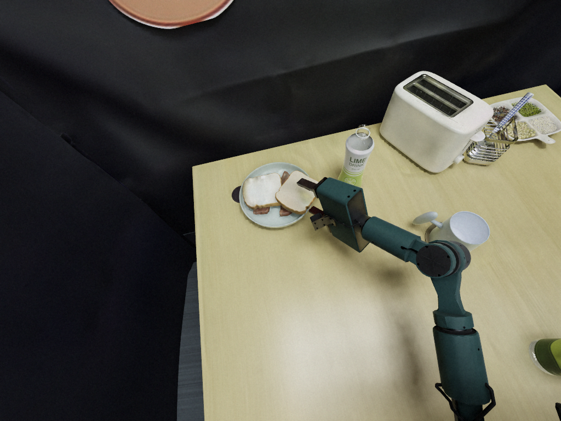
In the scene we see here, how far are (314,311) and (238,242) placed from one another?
0.26 meters

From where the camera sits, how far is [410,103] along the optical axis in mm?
623

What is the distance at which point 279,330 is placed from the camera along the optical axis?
22.11 inches

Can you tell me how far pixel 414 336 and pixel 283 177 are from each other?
0.49 metres

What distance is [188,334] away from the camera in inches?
50.09

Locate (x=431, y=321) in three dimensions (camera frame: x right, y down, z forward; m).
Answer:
(0.327, 0.240, 0.541)

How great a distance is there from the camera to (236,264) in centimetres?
64.0

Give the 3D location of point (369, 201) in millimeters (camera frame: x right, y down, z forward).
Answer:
(244, -25, 686)

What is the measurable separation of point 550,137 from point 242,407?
1.07 meters

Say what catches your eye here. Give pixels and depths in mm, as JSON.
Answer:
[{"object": "silver wire utensil holder", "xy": [491, 158], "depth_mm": 702}, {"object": "white toaster", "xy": [427, 134], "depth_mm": 629}, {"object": "bread slice", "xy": [257, 196], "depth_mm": 682}, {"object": "white divided tray", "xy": [548, 140], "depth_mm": 689}, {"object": "white cup", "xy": [470, 231], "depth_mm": 584}]

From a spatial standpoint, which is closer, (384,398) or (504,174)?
(384,398)

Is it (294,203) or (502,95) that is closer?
(294,203)

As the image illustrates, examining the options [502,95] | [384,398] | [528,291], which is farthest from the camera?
[502,95]

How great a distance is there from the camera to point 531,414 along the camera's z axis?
0.46 metres

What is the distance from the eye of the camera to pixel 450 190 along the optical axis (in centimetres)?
67.8

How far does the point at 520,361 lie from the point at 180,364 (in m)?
1.28

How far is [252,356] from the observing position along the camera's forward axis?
1.782 ft

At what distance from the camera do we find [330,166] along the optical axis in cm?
75.0
